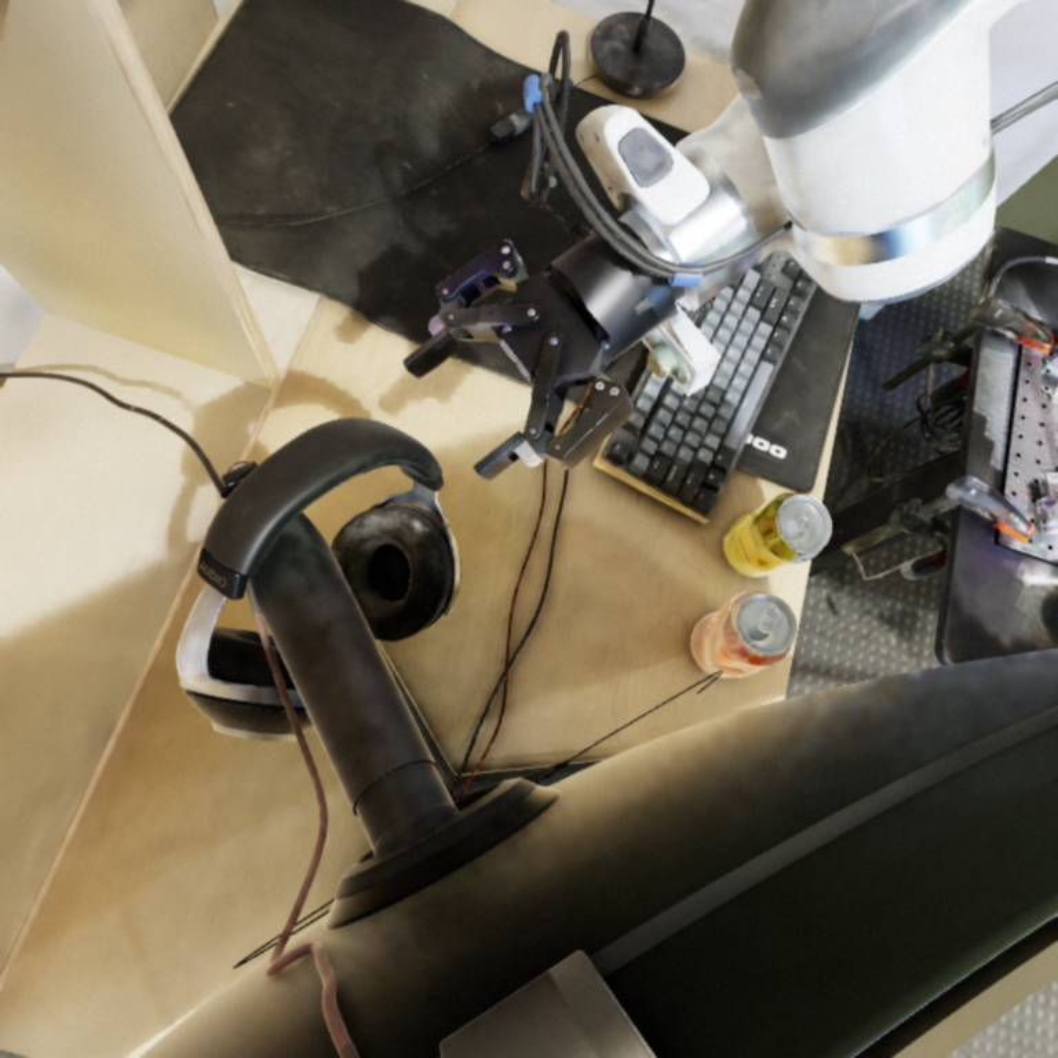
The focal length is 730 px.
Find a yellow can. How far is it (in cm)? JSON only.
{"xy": [784, 531], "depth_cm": 65.1}
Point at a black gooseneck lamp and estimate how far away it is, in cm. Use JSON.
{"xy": [628, 50], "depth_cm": 89.7}
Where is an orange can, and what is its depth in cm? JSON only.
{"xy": [758, 616], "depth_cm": 62.4}
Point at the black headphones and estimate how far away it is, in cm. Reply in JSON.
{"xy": [408, 590], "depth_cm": 56.7}
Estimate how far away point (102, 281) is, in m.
0.612
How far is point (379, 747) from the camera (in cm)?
33.5
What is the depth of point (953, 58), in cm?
29.3
